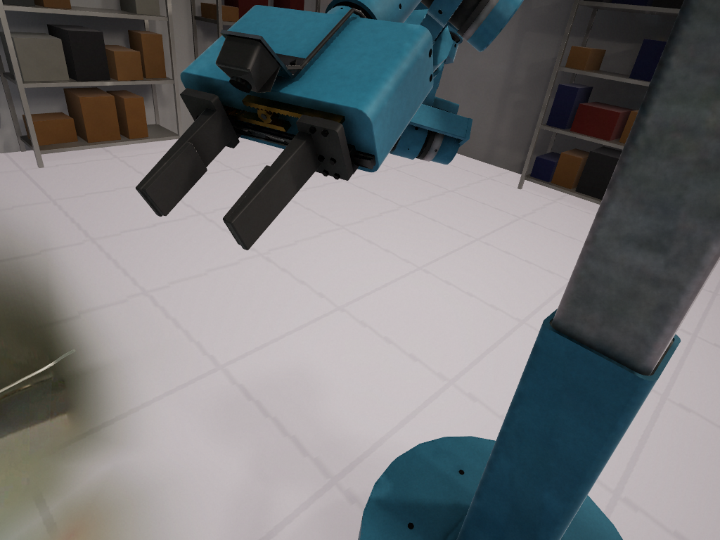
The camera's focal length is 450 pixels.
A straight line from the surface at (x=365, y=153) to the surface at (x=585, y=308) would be 42 centimetres long.
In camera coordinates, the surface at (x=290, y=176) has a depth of 25 centimetres.
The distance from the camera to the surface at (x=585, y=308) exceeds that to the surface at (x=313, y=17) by 26 centimetres.
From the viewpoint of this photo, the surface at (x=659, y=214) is 47 centimetres away.
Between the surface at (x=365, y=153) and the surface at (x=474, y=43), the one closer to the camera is the surface at (x=365, y=153).
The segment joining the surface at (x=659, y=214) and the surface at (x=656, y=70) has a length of 14 centimetres.
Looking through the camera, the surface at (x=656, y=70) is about 44 centimetres away.
